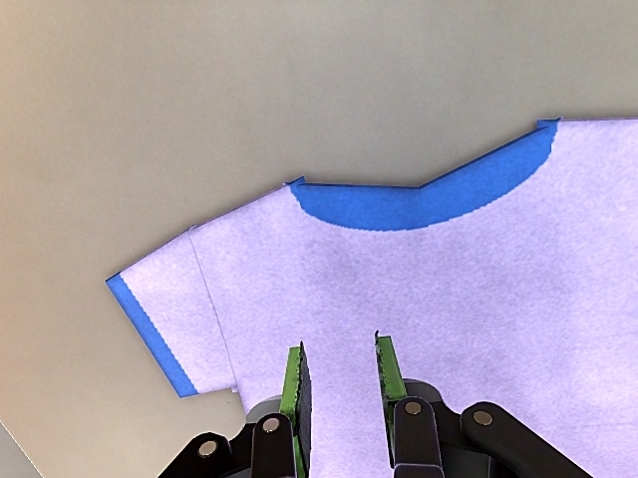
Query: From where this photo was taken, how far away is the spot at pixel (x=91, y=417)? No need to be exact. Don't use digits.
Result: Twenty-nine centimetres.
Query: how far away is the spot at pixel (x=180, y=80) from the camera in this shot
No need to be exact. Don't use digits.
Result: Twenty centimetres.
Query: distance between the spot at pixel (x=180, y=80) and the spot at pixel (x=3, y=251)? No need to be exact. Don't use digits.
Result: Eighteen centimetres.
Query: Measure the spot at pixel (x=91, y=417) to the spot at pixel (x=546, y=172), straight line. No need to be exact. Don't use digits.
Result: Thirty-eight centimetres.
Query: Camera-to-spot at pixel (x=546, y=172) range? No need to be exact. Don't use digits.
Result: Nineteen centimetres.
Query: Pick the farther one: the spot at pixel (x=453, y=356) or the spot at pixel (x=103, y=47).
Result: The spot at pixel (x=453, y=356).
